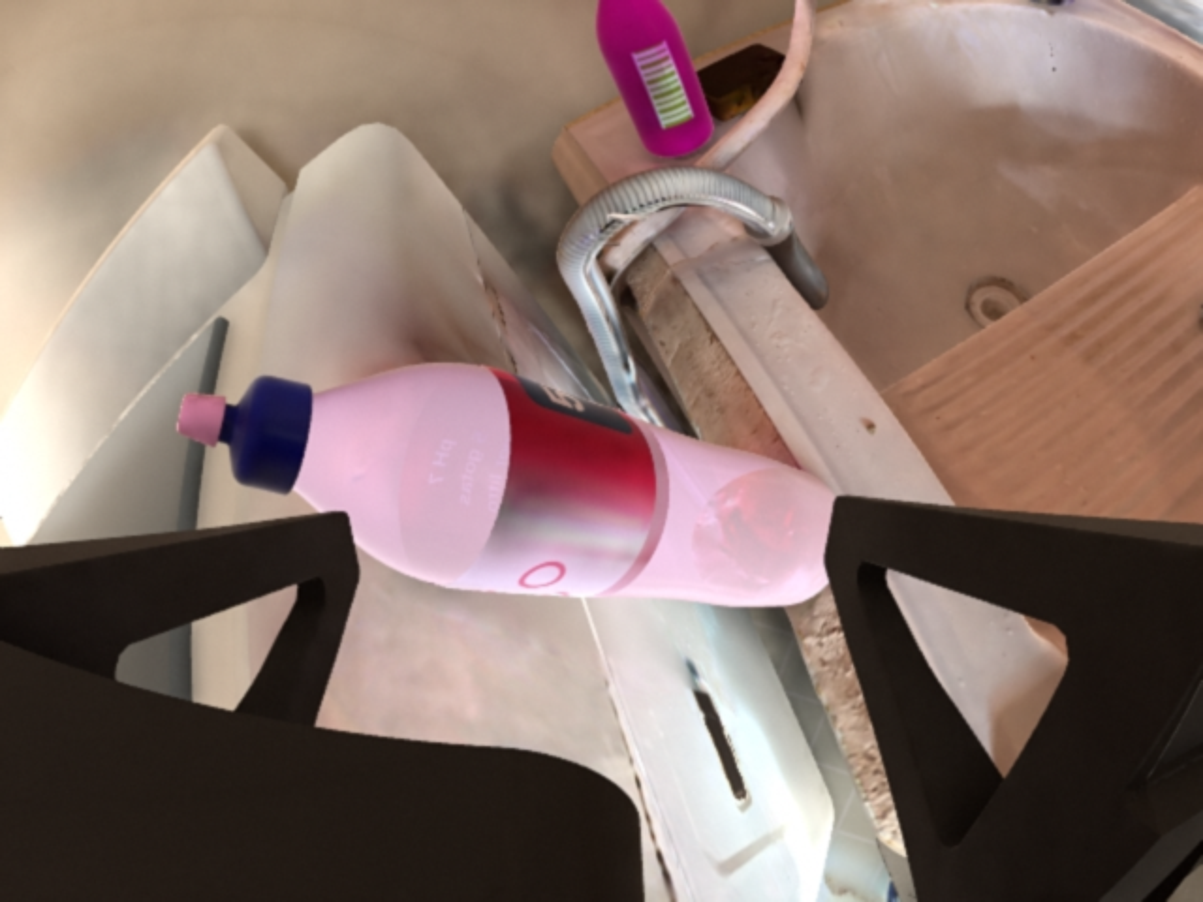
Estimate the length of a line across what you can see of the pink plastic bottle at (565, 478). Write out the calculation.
Real span ≈ 5.6 cm
Edge pixels: (554, 595), (574, 395)
Span in the image = √((574 − 554)² + (595 − 395)²) = 201 px
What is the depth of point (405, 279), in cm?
26.7
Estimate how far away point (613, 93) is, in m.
0.521
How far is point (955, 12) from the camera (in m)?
0.414
